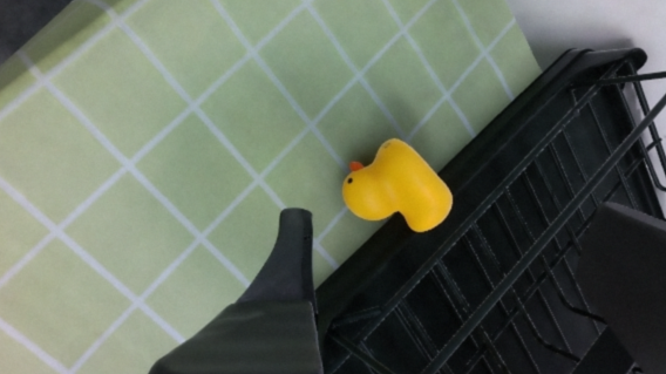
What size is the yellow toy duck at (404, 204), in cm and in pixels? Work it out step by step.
Real span ≈ 4.3 cm
Opposite edges: (369, 165), (427, 230)
Apparent span = √((427 − 369)² + (230 − 165)²) = 87 px
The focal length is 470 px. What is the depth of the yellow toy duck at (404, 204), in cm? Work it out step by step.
Depth = focal length × real span ÷ apparent span = 470 × 4.3 ÷ 87 = 23.2 cm
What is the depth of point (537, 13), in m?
0.330
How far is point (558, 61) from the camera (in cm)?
31.1
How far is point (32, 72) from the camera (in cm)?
18.7
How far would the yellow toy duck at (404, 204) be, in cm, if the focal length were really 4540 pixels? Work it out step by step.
Depth = focal length × real span ÷ apparent span = 4540 × 4.3 ÷ 87 = 224.4 cm
